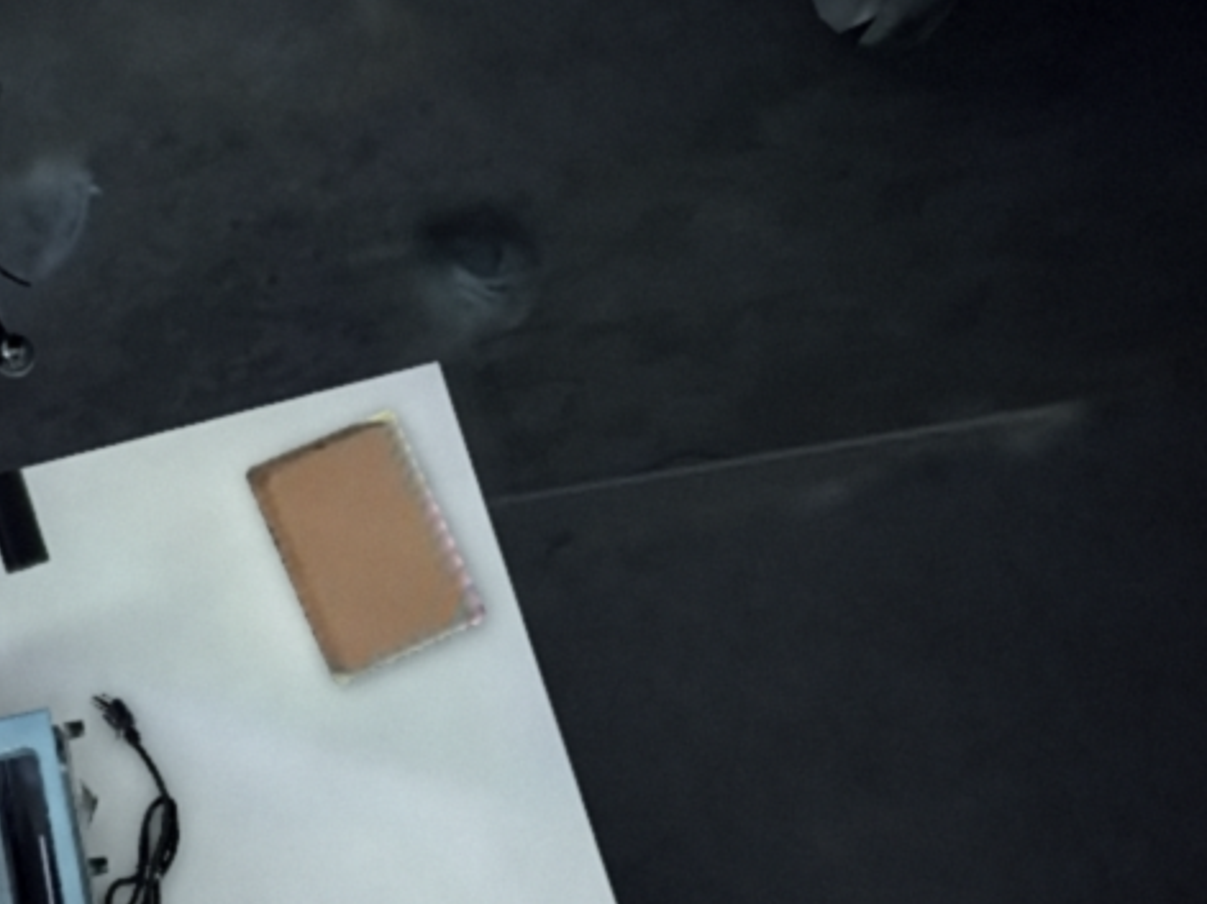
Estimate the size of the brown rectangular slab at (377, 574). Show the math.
Real size ≈ 26.7 cm
Endpoints: (318, 439), (412, 652)
Size in the image = √((412 − 318)² + (652 − 439)²) = 233 px
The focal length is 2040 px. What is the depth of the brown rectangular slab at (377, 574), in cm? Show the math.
Distance from the camera = focal length × real size ÷ size in the image = 2040 × 26.7 ÷ 233 = 233.8 cm
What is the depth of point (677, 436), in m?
3.272
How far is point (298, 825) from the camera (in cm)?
224.0
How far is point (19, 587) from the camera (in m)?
2.294
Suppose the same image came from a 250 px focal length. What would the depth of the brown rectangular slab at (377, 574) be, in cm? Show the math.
Distance from the camera = focal length × real size ÷ size in the image = 250 × 26.7 ÷ 233 = 28.6 cm
